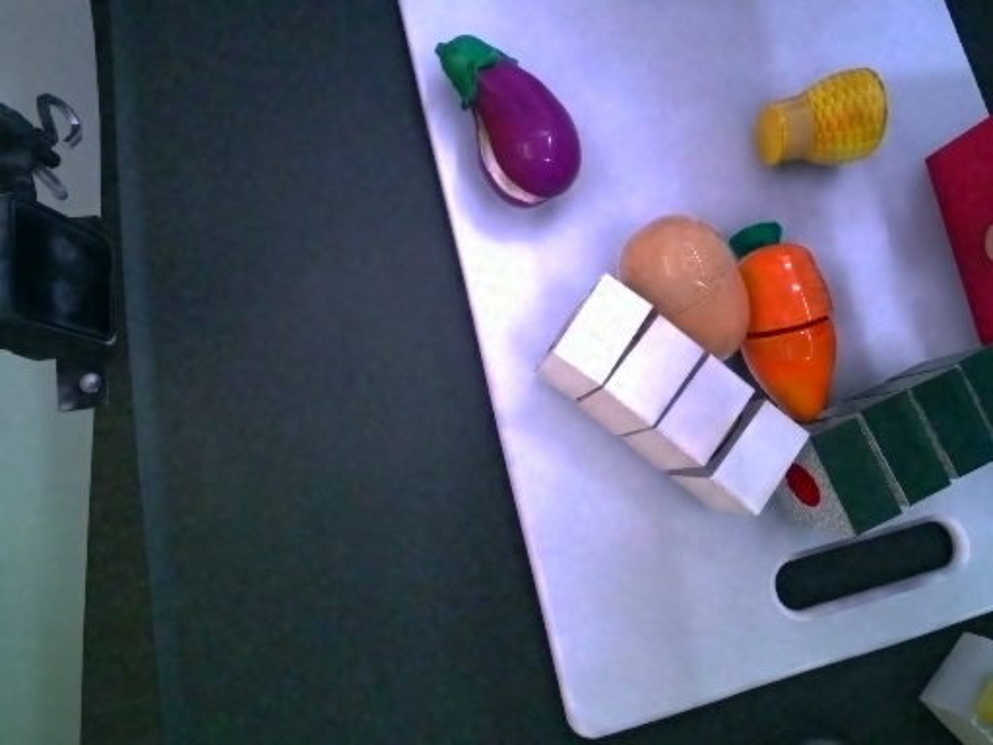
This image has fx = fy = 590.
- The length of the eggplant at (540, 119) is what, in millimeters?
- Approximately 72 mm.
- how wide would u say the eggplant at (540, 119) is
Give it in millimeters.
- Approximately 28 mm.
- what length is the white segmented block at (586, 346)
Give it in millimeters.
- Approximately 49 mm.
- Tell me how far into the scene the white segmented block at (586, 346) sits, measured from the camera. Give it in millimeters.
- Approximately 205 mm.
